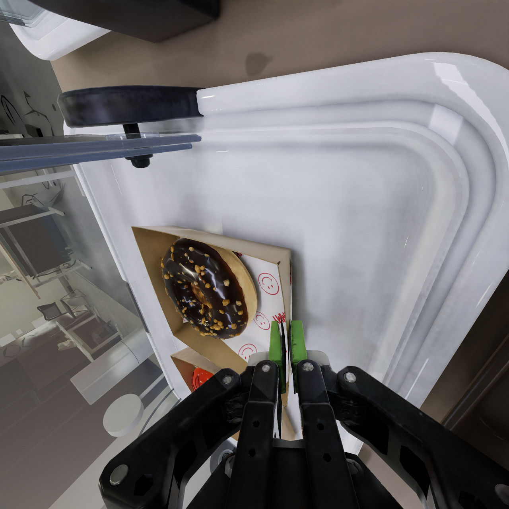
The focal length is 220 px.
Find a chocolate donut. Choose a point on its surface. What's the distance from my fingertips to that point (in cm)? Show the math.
Where the fingertips would meet: pixel (286, 333), depth: about 15.5 cm
Chocolate donut: pixel (221, 294), depth: about 15.6 cm
Ahead = object depth - fingertip depth = 15.6 - 15.5 = 0.1 cm
Right of the fingertips: about -4.5 cm
Down from the fingertips: about -2.6 cm
Distance = sqrt(ahead^2 + right^2 + down^2) = sqrt(0.1^2 + (-4.5)^2 + (-2.6)^2) = 5.2 cm
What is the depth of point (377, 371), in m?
0.13
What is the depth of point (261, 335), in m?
0.20
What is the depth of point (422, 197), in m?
0.09
